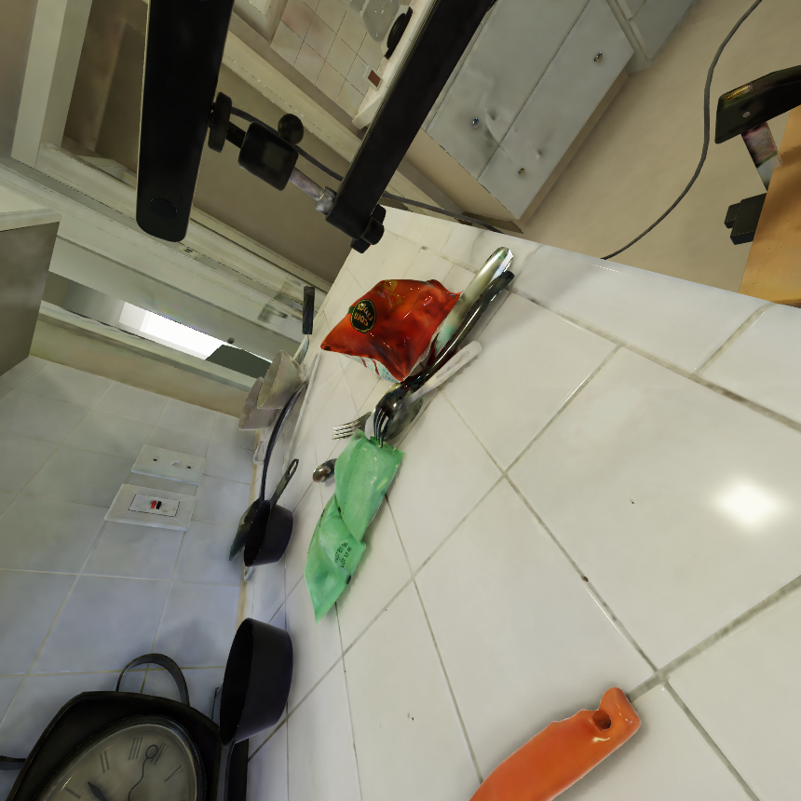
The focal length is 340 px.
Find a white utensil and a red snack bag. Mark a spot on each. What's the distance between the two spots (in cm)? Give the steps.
White utensil: at (459, 357), depth: about 29.4 cm
Red snack bag: at (400, 316), depth: about 33.7 cm
Offset across the image: about 6.8 cm
Depth offset = 33.7 - 29.4 = 4.3 cm
Straight-line distance = sqrt(offset across the image^2 + depth offset^2) = sqrt(6.8^2 + 4.3^2) = 8.0 cm
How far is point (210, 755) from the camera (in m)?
0.35
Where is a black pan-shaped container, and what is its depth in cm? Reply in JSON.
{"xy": [254, 660], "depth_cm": 32.1}
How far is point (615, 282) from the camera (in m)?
0.21
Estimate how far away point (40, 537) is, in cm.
45.8
